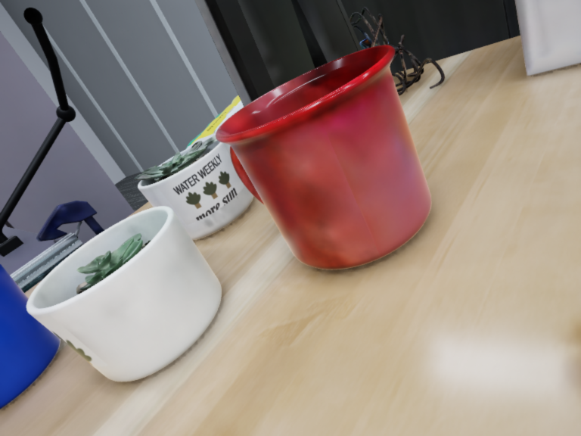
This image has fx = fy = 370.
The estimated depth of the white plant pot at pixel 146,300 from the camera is 163 mm.
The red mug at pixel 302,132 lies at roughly 140 mm from the camera.
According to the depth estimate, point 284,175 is 154 mm from the camera.
